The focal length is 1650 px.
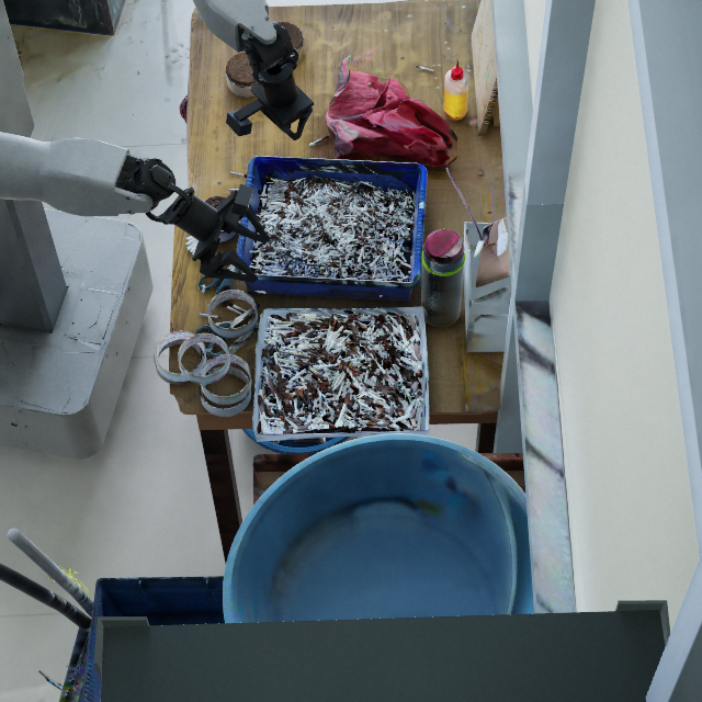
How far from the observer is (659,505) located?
1.524 metres

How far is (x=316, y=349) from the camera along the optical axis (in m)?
2.739

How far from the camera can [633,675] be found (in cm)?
132.2

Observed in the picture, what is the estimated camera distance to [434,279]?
2.673 meters

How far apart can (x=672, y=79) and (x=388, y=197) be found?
165.7 cm

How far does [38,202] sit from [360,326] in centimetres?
83.0

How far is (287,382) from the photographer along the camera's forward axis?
269.7 cm

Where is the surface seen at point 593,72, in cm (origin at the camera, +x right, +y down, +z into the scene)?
(28.3, -32.4, 192.1)

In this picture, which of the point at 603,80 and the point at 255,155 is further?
the point at 255,155

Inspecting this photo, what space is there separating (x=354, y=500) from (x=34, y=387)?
3.390 ft

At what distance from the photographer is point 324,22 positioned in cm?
316.6

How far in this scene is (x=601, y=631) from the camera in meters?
1.342

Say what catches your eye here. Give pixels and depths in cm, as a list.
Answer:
- blue rectangular tub [350,289]: 279.5 cm
- red cloth [380,119]: 293.3 cm
- empty white ring [218,330]: 277.1 cm

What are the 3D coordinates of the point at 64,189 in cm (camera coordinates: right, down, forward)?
(-44.5, -25.1, 255.4)

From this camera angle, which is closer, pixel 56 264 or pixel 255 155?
pixel 255 155

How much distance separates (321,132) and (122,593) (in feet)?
3.000

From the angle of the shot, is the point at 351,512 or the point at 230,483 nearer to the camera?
the point at 351,512

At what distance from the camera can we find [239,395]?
8.798 feet
